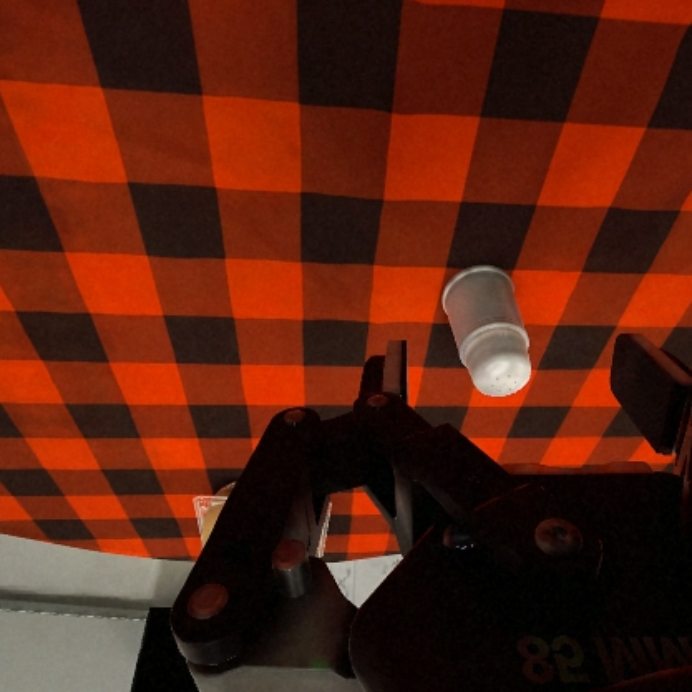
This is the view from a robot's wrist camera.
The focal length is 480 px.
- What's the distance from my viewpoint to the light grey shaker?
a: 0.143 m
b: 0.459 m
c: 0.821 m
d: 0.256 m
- d
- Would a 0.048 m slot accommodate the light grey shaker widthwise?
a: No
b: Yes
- b
